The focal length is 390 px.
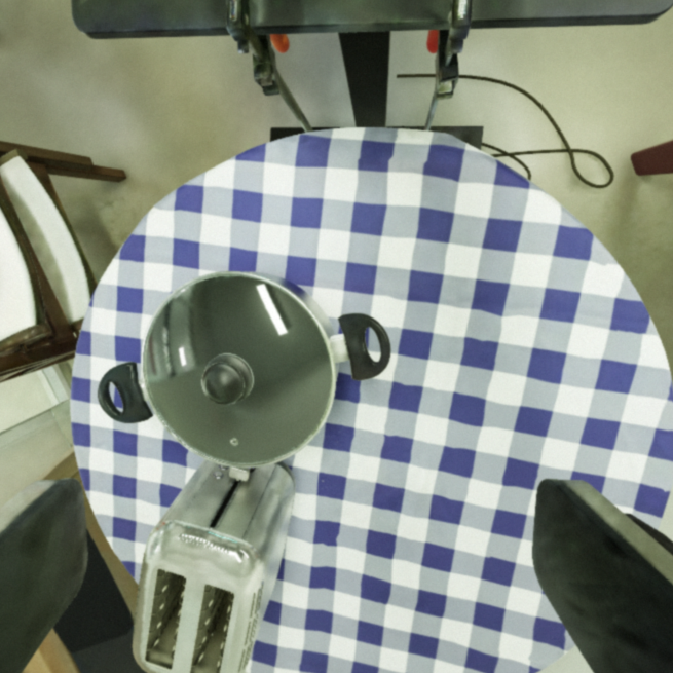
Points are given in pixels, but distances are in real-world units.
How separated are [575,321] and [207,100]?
4.099ft

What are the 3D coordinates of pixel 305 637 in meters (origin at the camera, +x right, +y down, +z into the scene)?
(-0.057, 0.492, 0.684)

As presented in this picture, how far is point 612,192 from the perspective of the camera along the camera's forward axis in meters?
1.154

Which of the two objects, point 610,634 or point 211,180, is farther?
point 211,180

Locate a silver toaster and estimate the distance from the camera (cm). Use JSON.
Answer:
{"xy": [209, 577], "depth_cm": 44.8}

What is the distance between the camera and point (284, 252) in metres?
0.542

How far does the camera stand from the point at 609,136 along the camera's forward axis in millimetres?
1121

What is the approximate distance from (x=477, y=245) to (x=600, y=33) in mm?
1059

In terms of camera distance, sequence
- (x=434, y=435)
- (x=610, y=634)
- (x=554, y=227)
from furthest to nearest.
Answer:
(x=434, y=435) > (x=554, y=227) > (x=610, y=634)

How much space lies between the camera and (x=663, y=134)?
43.64 inches

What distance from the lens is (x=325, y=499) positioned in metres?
0.621

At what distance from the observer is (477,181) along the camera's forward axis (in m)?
0.499

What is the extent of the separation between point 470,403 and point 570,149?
0.967m

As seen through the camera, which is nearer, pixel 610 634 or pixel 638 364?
pixel 610 634

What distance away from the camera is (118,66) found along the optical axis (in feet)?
3.912

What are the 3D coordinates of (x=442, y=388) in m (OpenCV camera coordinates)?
(0.145, 0.066, 0.565)

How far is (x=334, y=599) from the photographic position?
66.2cm

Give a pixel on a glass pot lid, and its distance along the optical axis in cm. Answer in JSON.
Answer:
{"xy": [207, 379], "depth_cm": 42.9}

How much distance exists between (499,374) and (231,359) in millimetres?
361
